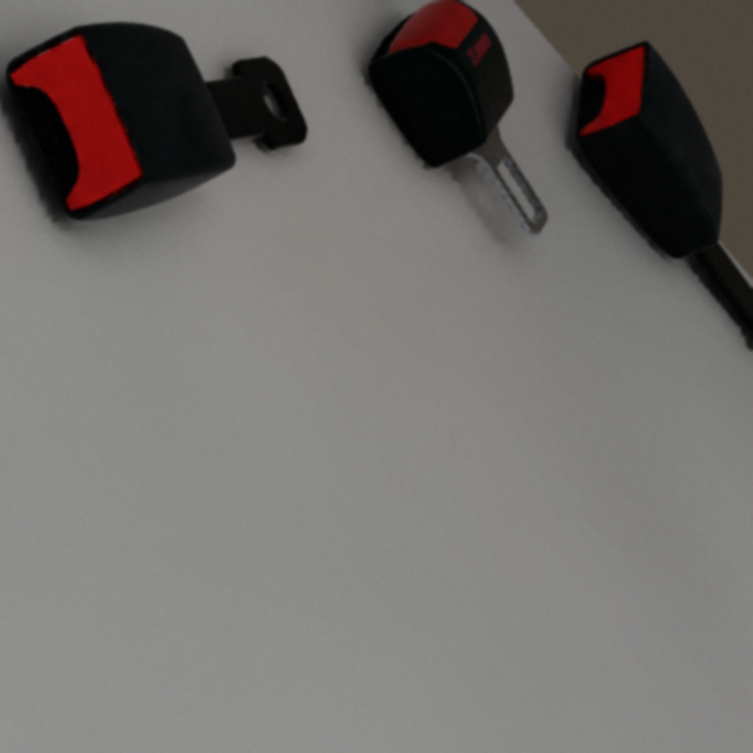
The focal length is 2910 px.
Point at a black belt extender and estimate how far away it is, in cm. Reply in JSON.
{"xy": [430, 101], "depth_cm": 98.9}
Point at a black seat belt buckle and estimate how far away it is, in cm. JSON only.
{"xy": [647, 162], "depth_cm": 109.9}
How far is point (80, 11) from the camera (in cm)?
86.9
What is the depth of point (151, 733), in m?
0.76
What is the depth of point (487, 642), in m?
0.91
